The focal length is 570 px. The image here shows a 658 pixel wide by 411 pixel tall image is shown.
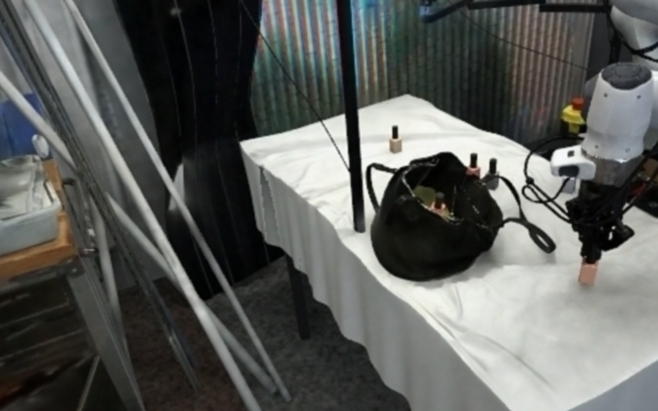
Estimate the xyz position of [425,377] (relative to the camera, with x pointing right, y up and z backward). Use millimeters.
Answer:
(191, -348, -1165)

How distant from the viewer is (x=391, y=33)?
230.9 centimetres

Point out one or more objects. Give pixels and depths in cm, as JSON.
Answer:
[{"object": "black bag", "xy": [410, 251], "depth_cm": 117.9}, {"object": "plastic tub", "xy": [16, 192], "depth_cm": 134.8}]

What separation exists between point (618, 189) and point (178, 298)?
1901 millimetres

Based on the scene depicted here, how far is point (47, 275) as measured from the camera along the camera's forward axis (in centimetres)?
130.5

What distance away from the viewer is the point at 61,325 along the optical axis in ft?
4.544

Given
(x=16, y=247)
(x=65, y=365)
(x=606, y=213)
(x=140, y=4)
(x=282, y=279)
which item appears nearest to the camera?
(x=606, y=213)

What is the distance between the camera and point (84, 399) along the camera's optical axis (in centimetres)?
132.5

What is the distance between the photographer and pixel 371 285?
124.9 cm

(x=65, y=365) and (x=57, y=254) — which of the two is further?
(x=65, y=365)

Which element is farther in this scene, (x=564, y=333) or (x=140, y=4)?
(x=140, y=4)

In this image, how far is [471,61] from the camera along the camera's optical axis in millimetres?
2498

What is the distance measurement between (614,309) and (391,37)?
1527 mm

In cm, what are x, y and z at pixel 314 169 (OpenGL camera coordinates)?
(-4.4, 10.4, -164.5)

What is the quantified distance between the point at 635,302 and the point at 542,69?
1778 mm

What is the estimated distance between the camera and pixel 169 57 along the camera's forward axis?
6.236ft

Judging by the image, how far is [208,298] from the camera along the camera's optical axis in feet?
7.889

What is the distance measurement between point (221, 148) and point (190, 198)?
23.1 centimetres
